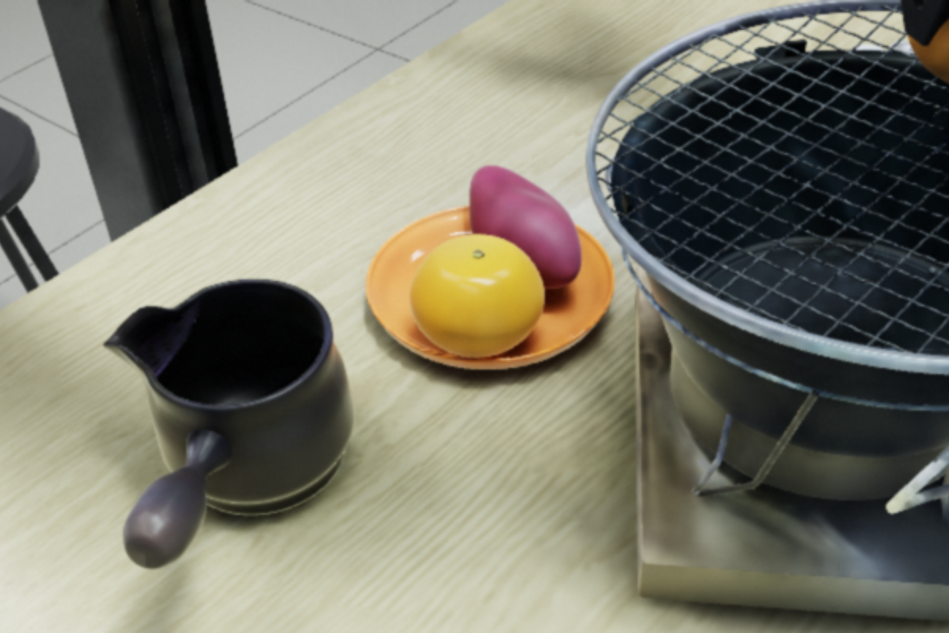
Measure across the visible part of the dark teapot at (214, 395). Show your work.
Real size ≈ 11.8 cm
Endpoints: (185, 300), (252, 514)
Apparent size = √((252 − 185)² + (514 − 300)²) = 224 px
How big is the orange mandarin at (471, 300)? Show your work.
Real size ≈ 7.2 cm
Endpoints: (431, 341), (521, 251)
Apparent size = √((521 − 431)² + (341 − 251)²) = 127 px
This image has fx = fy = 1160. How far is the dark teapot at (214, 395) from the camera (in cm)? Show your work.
Distance = focal length × real size / apparent size = 1160 × 11.8 / 224 = 61.1 cm
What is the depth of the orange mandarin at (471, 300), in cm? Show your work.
Distance = focal length × real size / apparent size = 1160 × 7.2 / 127 = 65.8 cm
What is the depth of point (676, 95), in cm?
56.5
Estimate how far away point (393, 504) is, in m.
0.61
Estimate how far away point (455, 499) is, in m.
0.61
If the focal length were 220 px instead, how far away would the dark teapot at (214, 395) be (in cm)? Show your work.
Distance = focal length × real size / apparent size = 220 × 11.8 / 224 = 11.6 cm
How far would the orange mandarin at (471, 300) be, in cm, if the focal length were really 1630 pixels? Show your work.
Distance = focal length × real size / apparent size = 1630 × 7.2 / 127 = 92.4 cm
